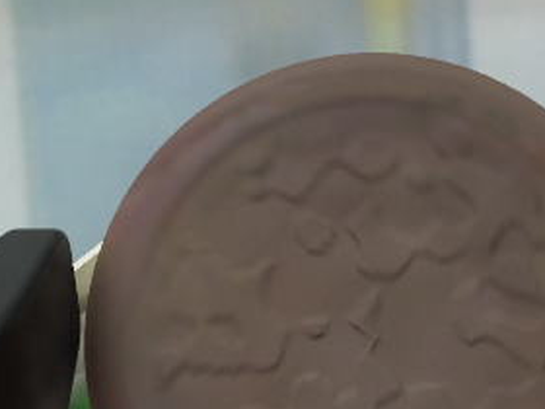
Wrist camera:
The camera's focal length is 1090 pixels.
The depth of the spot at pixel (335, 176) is 0.085 m.
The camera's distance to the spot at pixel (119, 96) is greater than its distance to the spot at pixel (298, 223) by 0.085 m.
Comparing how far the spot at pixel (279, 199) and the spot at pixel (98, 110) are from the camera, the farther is the spot at pixel (98, 110).
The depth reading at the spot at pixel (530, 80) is 0.163 m.
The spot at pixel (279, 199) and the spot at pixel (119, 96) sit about 0.089 m from each other.
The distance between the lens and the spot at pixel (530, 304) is 0.083 m.
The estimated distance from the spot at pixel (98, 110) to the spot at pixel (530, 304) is 0.101 m.
